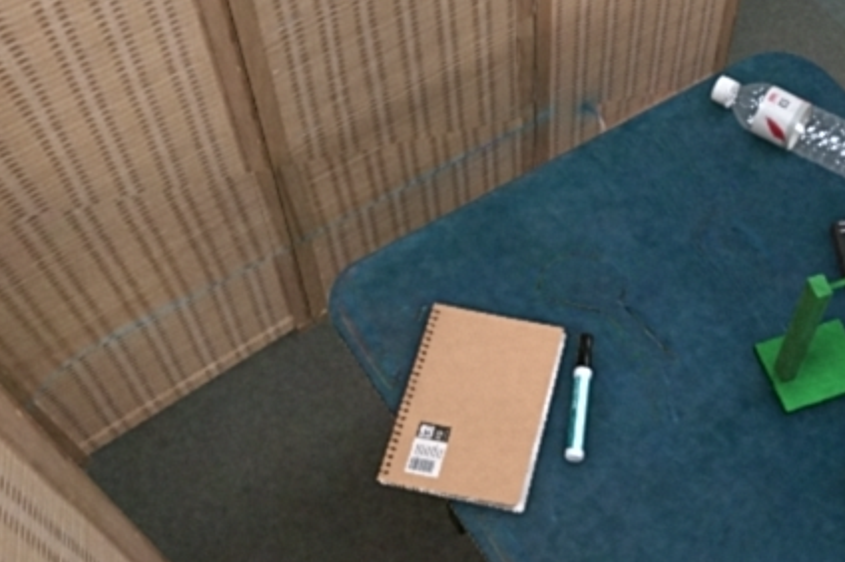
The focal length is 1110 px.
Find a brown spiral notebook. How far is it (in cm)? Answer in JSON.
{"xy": [451, 445], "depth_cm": 114.0}
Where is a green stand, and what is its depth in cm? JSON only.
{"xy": [798, 365], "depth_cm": 116.3}
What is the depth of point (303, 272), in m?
1.919
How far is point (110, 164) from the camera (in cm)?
146.4
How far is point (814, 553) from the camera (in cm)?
110.1
